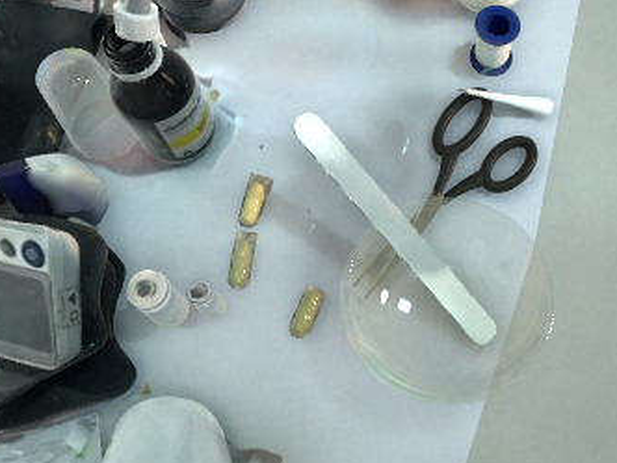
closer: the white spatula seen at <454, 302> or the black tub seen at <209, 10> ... The white spatula.
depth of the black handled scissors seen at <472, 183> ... 44 centimetres.
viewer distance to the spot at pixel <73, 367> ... 42 centimetres.
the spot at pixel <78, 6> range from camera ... 53 centimetres.
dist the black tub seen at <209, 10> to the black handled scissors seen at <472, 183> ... 22 centimetres.
